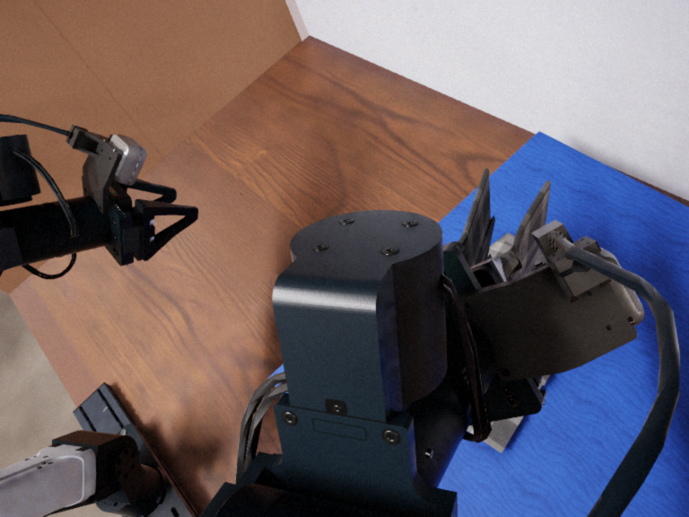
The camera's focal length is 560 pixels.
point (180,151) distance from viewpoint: 1.147 m
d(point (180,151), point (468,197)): 0.663 m
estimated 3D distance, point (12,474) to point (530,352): 0.519 m
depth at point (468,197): 0.739 m
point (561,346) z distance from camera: 0.272 m
